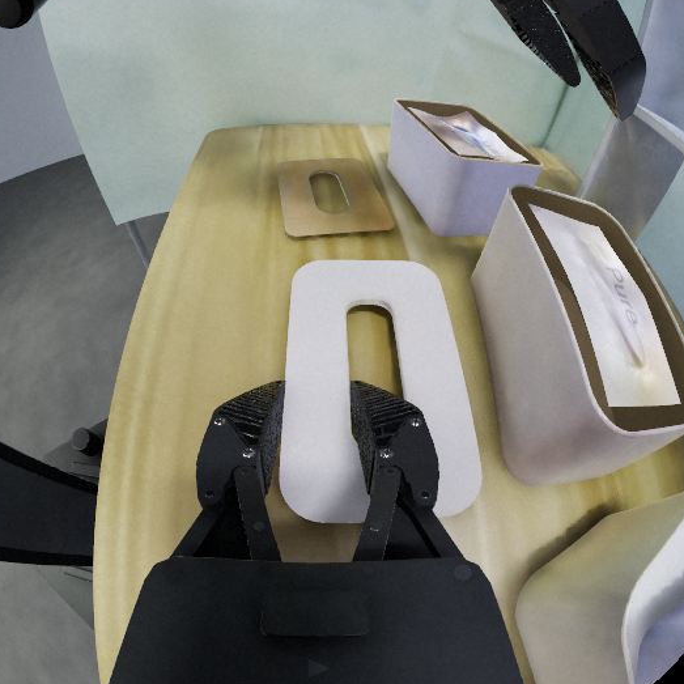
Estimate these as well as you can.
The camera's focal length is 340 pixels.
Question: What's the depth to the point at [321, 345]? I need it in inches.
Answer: approximately 8.0 inches

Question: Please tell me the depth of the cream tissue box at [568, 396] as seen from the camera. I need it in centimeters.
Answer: approximately 13.0 centimeters

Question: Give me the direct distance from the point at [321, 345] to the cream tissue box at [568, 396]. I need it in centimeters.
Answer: approximately 13.8 centimeters

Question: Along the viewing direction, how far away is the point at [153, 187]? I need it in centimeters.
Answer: approximately 50.0 centimeters

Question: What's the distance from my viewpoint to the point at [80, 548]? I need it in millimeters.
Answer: approximately 333 millimeters

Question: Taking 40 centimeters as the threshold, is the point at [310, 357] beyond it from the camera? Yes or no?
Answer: no

